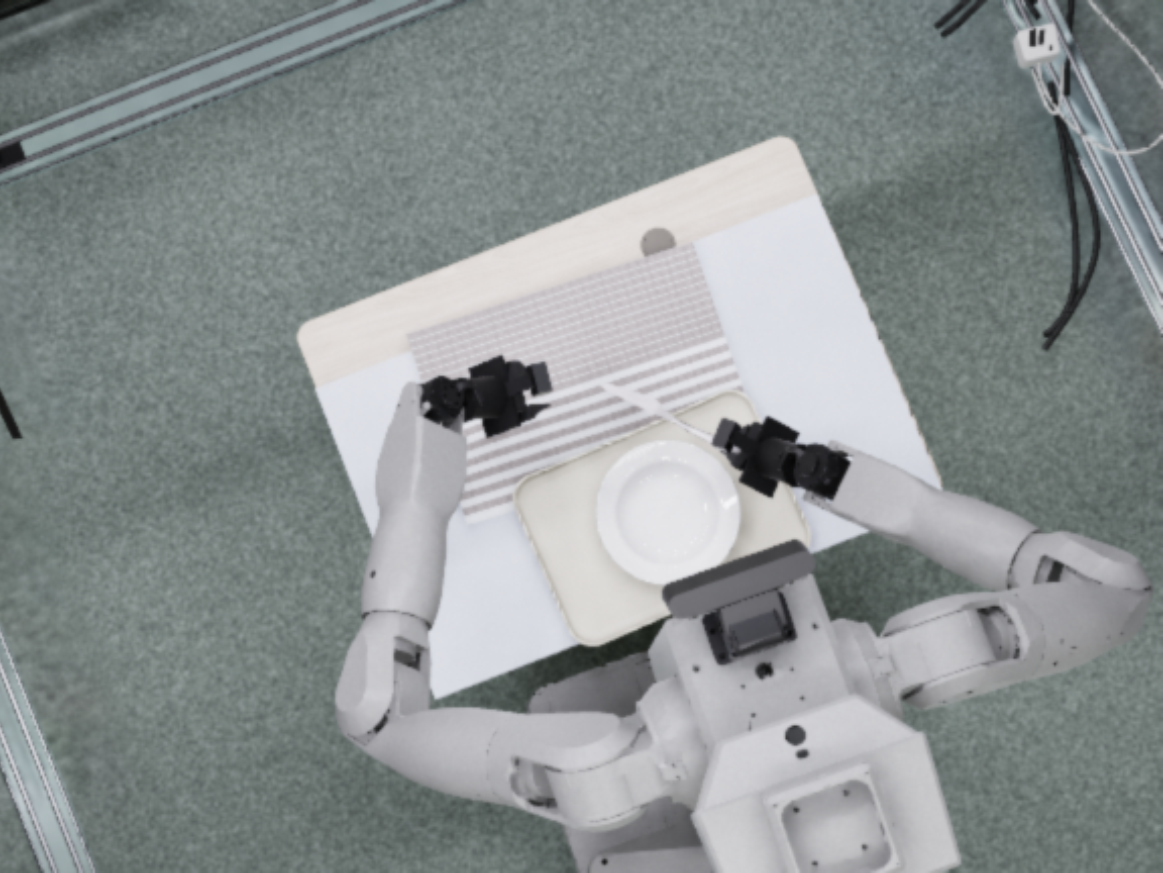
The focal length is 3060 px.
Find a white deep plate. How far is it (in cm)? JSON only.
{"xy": [659, 508], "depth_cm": 446.7}
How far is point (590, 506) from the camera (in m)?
4.48
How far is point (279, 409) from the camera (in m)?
5.22
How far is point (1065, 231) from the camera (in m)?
5.21
